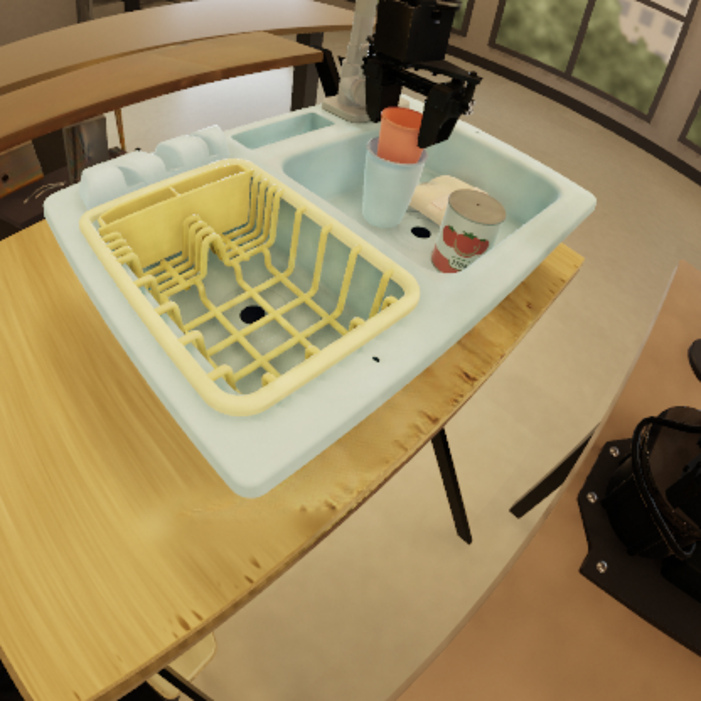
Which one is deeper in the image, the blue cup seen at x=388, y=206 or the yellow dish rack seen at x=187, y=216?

The blue cup.

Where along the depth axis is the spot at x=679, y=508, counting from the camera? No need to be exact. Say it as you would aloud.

Twenty-two centimetres.

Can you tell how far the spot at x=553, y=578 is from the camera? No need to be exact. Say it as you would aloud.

Twenty-six centimetres.

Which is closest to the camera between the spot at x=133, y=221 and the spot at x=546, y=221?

The spot at x=133, y=221.

